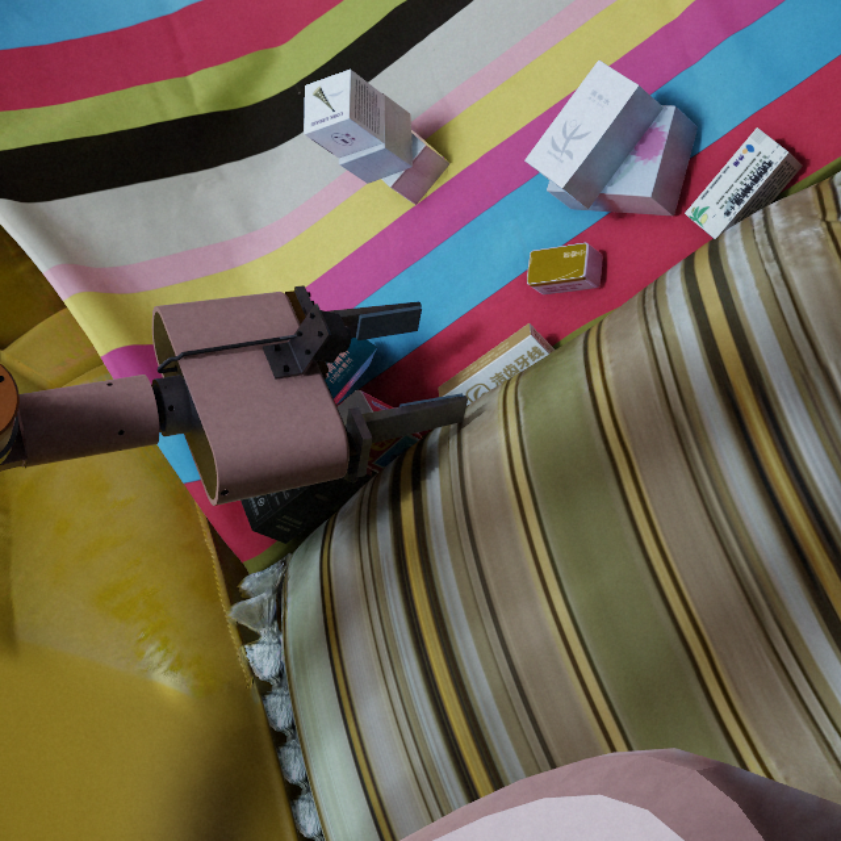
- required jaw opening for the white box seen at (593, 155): 0.05 metres
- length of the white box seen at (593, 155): 0.08 metres
